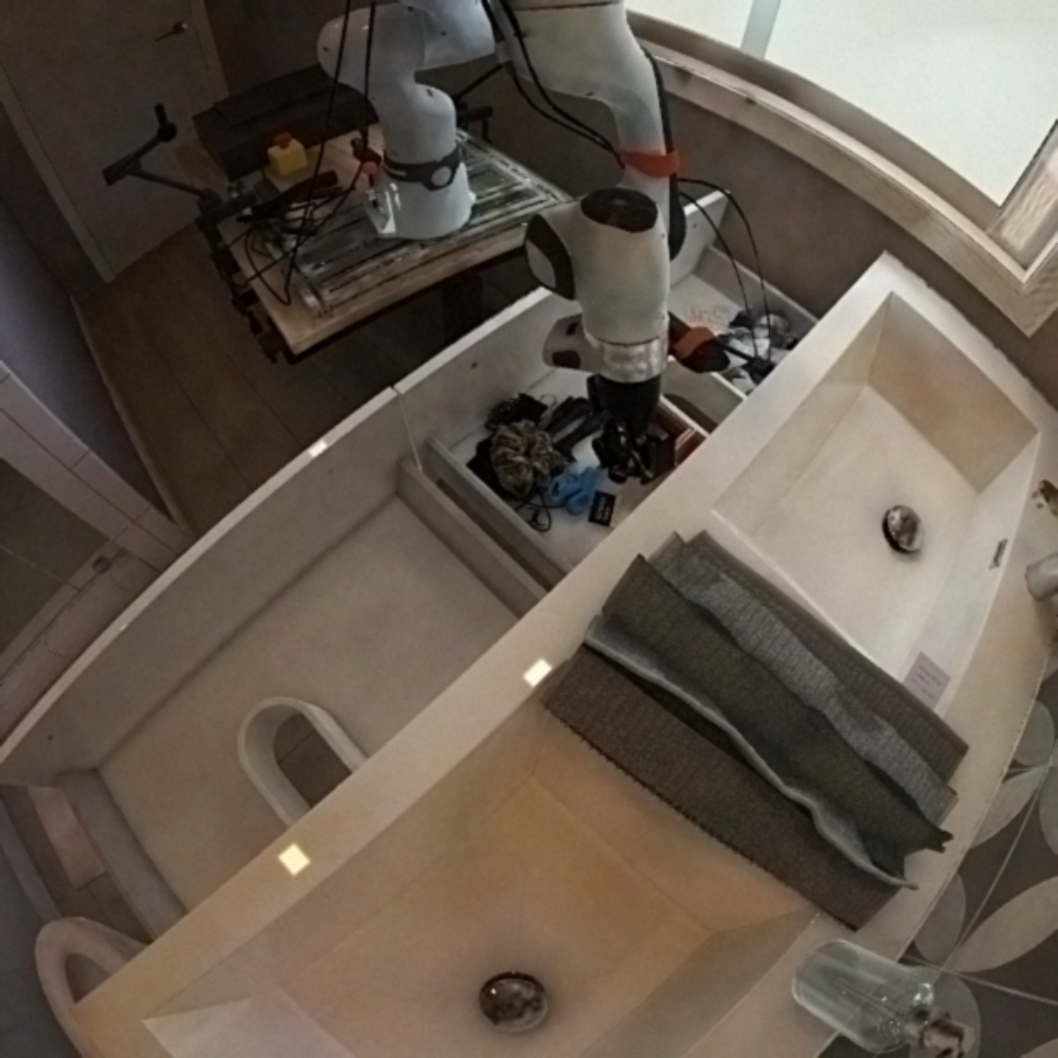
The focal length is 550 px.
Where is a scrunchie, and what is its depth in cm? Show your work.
Position in the image: (514, 443)
Edges: (510, 425), (537, 484)
Span in the image = √((537 − 510)² + (484 − 425)²) = 65 px
Physical span ≈ 9.2 cm
Depth = focal length × physical span / span in the image = 550 × 9.2 / 65 = 77.8 cm
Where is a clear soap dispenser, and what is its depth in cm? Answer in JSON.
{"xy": [873, 1014], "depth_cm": 21.8}
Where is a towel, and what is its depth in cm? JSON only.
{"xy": [714, 633], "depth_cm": 37.6}
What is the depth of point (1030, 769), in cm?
35.5
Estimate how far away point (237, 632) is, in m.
0.686
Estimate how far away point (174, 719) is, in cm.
62.8
